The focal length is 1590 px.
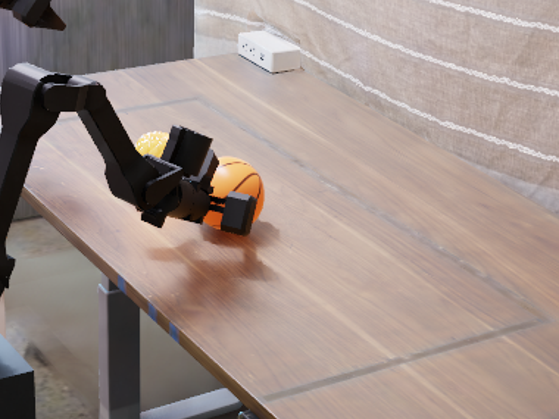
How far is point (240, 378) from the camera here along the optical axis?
2112mm

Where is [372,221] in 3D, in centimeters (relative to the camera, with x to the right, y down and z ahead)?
(15.2, 1.9, 258.9)

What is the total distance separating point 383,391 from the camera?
6.862 feet

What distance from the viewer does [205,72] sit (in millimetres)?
3231

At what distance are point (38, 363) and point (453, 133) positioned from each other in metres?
1.45

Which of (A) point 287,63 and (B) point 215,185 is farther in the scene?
(A) point 287,63

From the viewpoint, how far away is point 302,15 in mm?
3197

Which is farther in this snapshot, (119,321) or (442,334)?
(119,321)

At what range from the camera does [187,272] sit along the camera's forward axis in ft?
7.86

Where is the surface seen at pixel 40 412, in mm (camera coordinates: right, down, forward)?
(-549, 467, 3673)

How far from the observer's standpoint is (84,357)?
3910 mm

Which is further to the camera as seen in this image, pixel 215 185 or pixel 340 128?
pixel 340 128

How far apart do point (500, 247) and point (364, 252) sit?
221 mm

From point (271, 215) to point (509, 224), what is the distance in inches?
15.35

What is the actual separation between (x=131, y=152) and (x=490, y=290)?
0.58 metres

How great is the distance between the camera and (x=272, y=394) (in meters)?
2.08

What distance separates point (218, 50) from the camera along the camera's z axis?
3483mm
